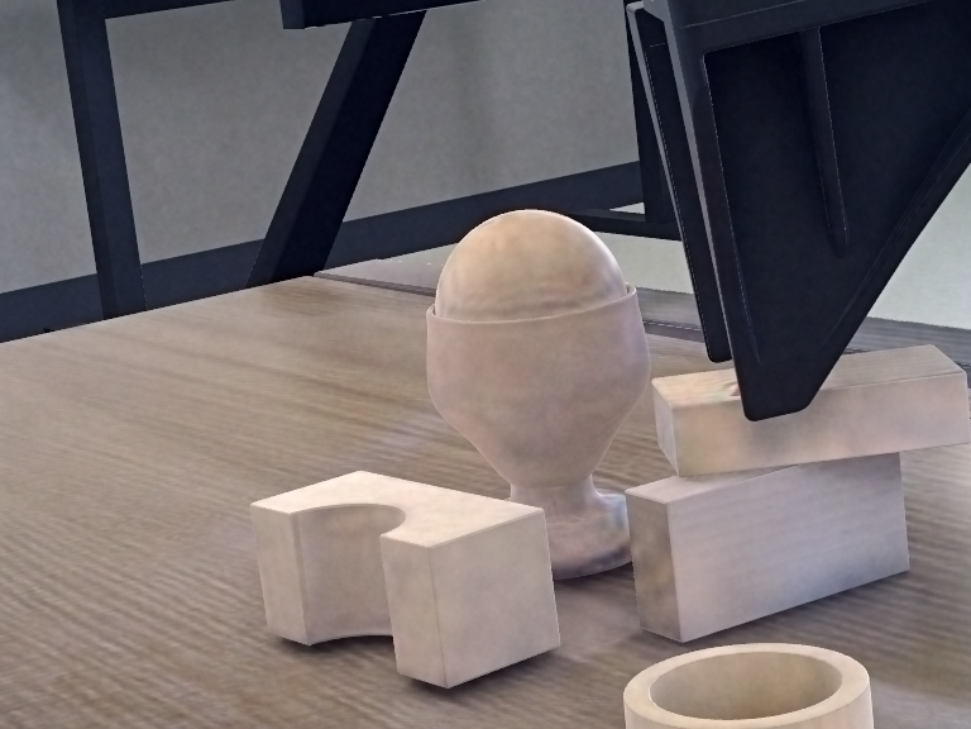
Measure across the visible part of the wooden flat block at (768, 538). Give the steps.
Actual span ~ 3.0 cm
Edges: (761, 468), (777, 612)
Apparent span = sqrt((777 - 761)**2 + (612 - 468)**2) = 145 px
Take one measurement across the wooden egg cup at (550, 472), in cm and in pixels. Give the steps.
Actual span ~ 5.9 cm
Edges: (533, 318), (562, 579)
Apparent span = sqrt((562 - 533)**2 + (579 - 318)**2) = 263 px
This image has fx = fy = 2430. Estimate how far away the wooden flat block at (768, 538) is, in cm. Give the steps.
Depth = focal length * actual span / apparent span = 2430 * 3.0 / 145 = 50.3 cm
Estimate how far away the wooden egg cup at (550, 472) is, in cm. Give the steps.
Depth = focal length * actual span / apparent span = 2430 * 5.9 / 263 = 54.5 cm
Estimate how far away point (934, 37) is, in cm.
45.3
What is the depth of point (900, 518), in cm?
50.9
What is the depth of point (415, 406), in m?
0.717
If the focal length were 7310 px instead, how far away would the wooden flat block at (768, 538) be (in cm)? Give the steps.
Depth = focal length * actual span / apparent span = 7310 * 3.0 / 145 = 151.2 cm
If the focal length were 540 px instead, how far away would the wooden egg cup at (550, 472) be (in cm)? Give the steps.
Depth = focal length * actual span / apparent span = 540 * 5.9 / 263 = 12.1 cm
